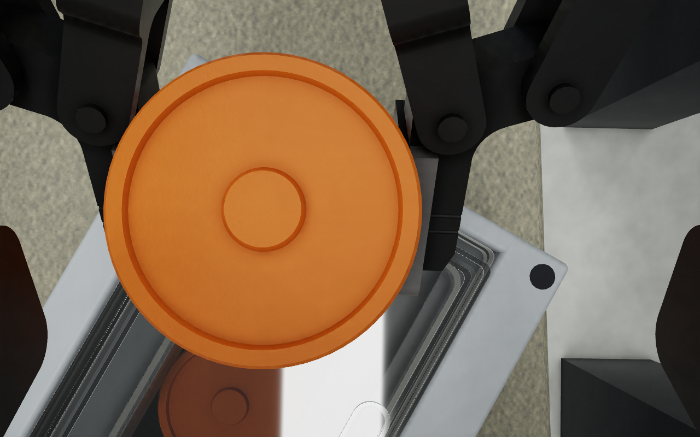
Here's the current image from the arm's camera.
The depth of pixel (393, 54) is 0.309 m.
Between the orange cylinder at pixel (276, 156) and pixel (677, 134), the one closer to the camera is the orange cylinder at pixel (276, 156).
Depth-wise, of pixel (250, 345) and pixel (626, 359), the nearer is pixel (250, 345).
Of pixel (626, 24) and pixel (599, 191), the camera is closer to pixel (626, 24).
